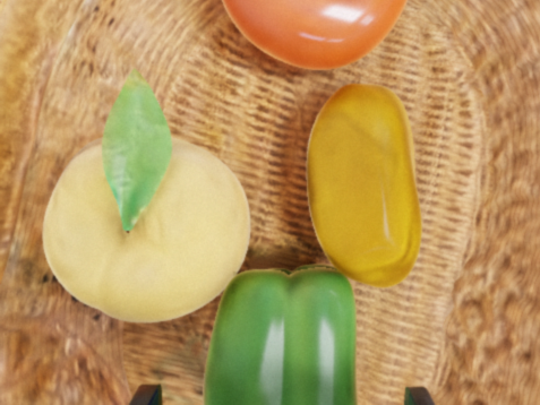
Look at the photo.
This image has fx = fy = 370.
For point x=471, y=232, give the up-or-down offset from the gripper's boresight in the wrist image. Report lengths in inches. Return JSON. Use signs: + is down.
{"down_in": -1.6}
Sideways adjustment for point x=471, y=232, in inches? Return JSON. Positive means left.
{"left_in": -3.9}
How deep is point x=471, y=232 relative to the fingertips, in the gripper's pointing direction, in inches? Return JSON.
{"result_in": 2.4}
